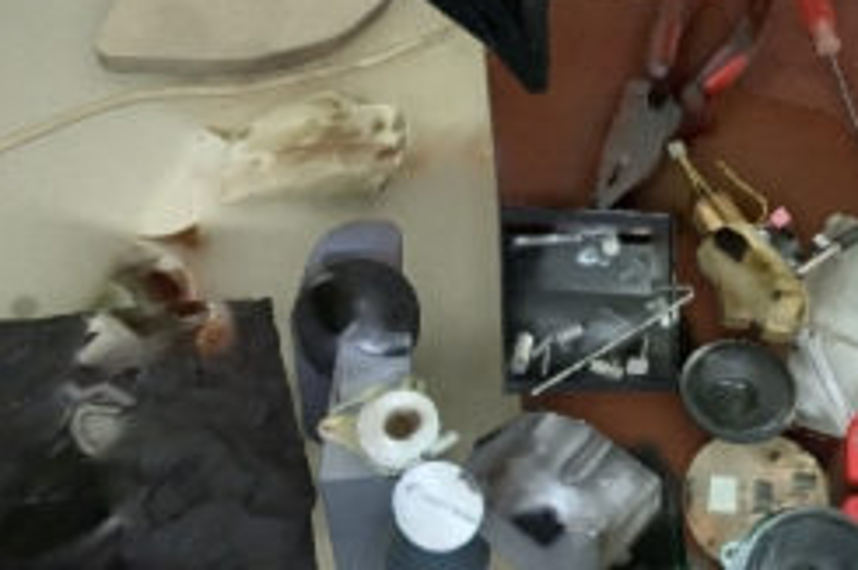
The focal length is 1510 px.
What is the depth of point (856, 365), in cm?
76.7
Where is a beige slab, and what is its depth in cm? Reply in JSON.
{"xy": [225, 22], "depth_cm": 108.8}
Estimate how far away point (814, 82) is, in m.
0.869
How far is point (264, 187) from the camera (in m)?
1.015
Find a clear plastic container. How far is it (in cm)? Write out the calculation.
Pixel: (583, 515)
Edges: (479, 437), (623, 552)
Span in the image = sqrt((623 - 479)**2 + (552 - 437)**2) = 184 px
Physical span ~ 8.6 cm
Distance = focal length * physical span / span in the image = 1510 * 8.6 / 184 = 70.6 cm
